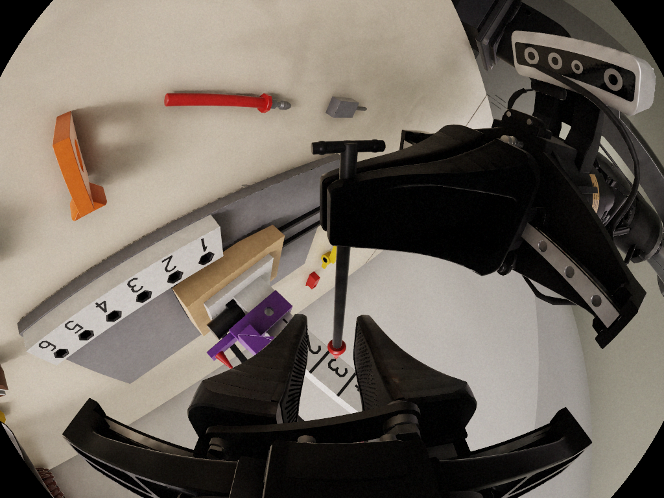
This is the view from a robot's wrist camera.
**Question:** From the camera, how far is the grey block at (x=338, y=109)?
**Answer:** Roughly 0.174 m from the viewpoint.

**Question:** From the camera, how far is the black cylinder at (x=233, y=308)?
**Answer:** Roughly 0.194 m from the viewpoint.

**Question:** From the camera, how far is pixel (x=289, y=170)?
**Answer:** Roughly 0.201 m from the viewpoint.

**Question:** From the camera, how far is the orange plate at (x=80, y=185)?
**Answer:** Roughly 0.059 m from the viewpoint.

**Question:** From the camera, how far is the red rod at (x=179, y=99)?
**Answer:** Roughly 0.087 m from the viewpoint.

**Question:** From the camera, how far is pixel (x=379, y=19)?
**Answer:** Roughly 0.131 m from the viewpoint.

